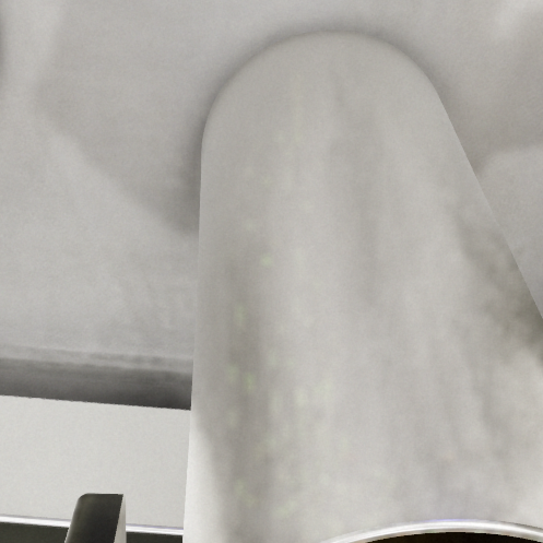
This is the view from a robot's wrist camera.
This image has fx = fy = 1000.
**Nearer to camera: point 427,191, or point 68,387? Answer in a sentence.**
I'd say point 427,191.

**how far away is point 406,435 from the camera in this shot
Measure in cm. Answer in a sentence.**
That's 14.1 centimetres.

**Compute the depth of point 102,40 in camera coordinates. Measure in cm. Tell me briefly.**
Roughly 29.5 centimetres.

**distance from camera to point 124,272, in cm? Answer in a sentence.**
It's about 33.5 centimetres away.

**Find the real distance, not the image one, between point 102,40 and point 124,272. Measure in cm. Tell me briefly.**
Roughly 7.8 centimetres in a straight line.

**Estimate the camera's range to point 60,235. Measure in cm. Answer in a sentence.**
I'd say 32.7 centimetres.

**Is point 483,157 out past 20 centimetres from the camera? Answer yes or no.**
yes

